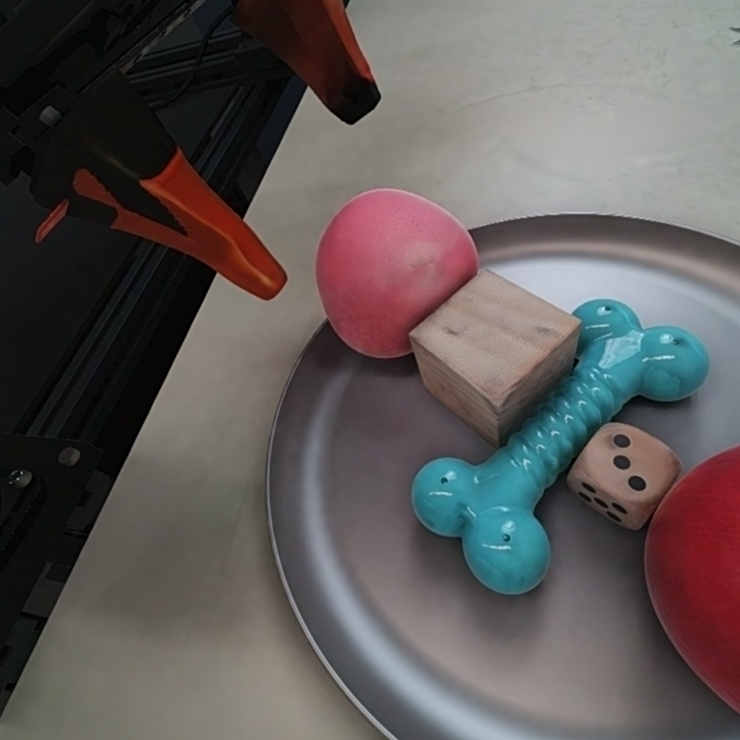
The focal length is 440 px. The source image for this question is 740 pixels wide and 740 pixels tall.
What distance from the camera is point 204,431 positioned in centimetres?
25.4

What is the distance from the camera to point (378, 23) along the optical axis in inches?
20.07

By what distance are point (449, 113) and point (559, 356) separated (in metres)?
0.284

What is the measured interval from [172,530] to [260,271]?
147mm

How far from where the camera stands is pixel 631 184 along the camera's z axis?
0.271m

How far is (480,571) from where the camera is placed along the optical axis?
0.156 metres

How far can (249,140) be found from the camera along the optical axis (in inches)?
20.26

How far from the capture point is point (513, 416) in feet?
0.595

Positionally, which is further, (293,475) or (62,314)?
(62,314)

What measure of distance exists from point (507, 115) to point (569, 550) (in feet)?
1.051

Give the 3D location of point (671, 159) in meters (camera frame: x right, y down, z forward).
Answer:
(0.186, -0.130, 0.274)

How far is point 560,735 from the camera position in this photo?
144mm

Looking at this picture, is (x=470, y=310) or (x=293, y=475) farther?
(x=293, y=475)

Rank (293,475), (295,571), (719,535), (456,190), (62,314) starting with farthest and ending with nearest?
1. (62,314)
2. (456,190)
3. (293,475)
4. (295,571)
5. (719,535)

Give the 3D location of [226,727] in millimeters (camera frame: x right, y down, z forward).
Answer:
(-56, 139, 172)

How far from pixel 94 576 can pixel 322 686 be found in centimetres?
13.2

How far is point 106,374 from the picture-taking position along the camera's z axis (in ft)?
1.125
